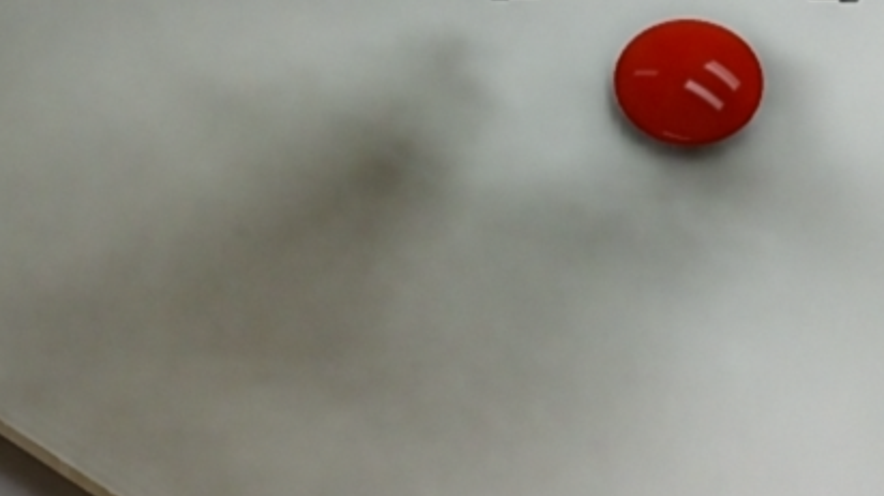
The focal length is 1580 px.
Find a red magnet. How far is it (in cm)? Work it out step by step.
Location: (698, 76)
Opposite edges: (613, 82), (763, 82)
Size in the image = 763 - 613 = 150 px
Actual size ≈ 3.9 cm
Distance from the camera = focal length · actual size / size in the image = 1580 · 3.9 / 150 = 41.1 cm
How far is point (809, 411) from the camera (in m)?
0.368
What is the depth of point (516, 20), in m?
0.429
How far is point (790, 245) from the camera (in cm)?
39.1
